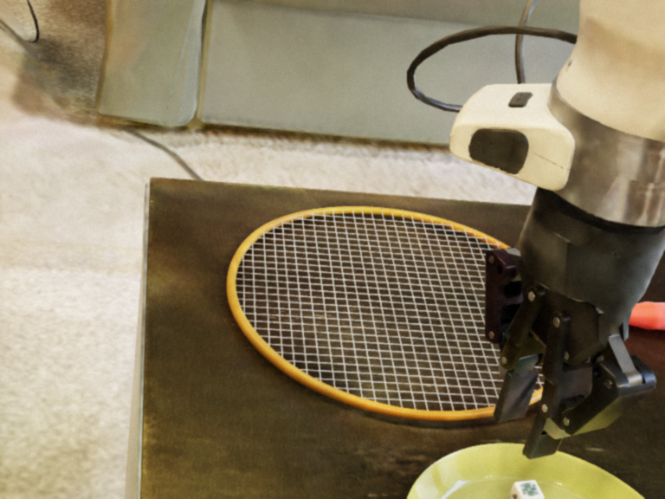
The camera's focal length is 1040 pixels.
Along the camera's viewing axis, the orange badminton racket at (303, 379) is 0.77 m out.
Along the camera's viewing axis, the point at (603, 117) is 0.50 m out.
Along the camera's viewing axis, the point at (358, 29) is 1.83 m out.
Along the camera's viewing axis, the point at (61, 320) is 1.43 m out.
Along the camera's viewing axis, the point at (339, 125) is 1.92 m out.
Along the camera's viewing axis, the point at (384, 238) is 0.97 m out.
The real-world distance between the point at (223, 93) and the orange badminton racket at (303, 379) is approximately 1.16 m.
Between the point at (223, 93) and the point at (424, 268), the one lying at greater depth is the point at (223, 93).
